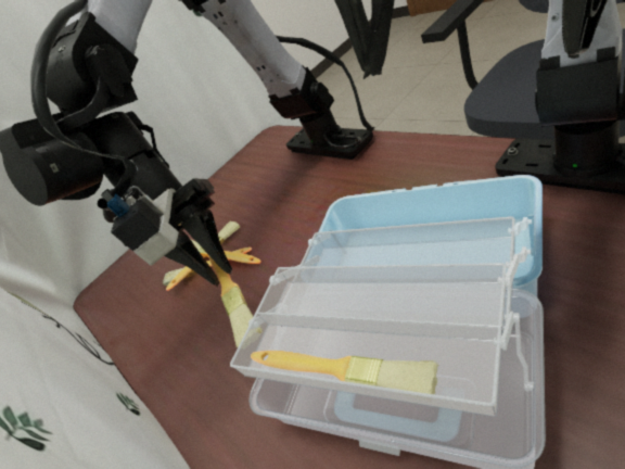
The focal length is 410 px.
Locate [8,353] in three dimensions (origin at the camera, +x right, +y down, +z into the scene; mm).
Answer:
(-228, 89, 309)

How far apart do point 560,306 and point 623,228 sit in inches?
4.66

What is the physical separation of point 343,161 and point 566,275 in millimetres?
443

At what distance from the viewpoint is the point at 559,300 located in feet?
1.318

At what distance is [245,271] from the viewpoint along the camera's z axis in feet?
2.139

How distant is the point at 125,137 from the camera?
418 millimetres

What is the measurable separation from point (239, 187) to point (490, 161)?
1.648 ft

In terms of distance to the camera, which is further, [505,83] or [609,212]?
[505,83]

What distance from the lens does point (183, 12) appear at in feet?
2.708

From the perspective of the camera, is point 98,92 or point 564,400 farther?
point 98,92

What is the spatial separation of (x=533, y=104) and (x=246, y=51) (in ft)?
2.690

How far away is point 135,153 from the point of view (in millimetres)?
420

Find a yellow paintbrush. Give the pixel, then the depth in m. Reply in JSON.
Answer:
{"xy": [294, 362], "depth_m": 0.349}

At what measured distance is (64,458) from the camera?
221mm

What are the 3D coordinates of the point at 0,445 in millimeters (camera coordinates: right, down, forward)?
(-134, 91, 177)

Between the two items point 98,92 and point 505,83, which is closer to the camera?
point 98,92

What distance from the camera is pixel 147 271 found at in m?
0.784

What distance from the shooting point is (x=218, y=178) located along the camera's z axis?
94.9 centimetres
